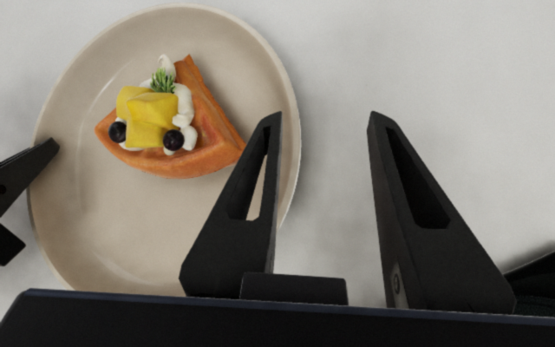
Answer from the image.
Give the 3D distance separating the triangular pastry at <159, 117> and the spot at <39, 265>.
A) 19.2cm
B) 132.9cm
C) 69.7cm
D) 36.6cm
A)
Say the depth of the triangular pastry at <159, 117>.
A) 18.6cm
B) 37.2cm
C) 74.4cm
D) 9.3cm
A)
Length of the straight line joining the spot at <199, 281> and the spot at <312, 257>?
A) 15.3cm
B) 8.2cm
A)
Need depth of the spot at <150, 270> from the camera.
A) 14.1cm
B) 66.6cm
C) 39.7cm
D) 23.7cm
D)
